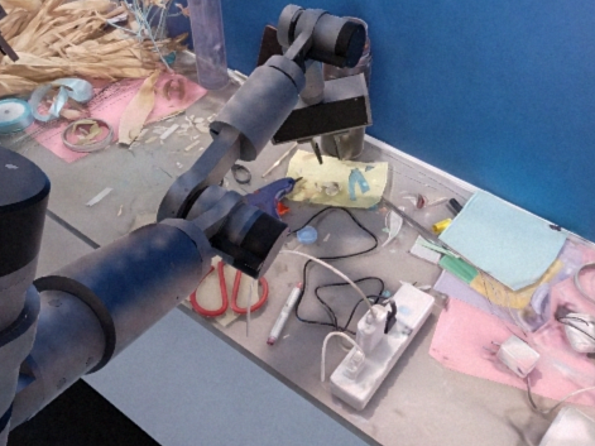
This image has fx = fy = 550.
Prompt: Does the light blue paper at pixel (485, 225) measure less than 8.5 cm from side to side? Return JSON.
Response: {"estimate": false}

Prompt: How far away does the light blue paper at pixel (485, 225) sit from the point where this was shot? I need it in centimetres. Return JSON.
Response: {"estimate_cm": 93.6}

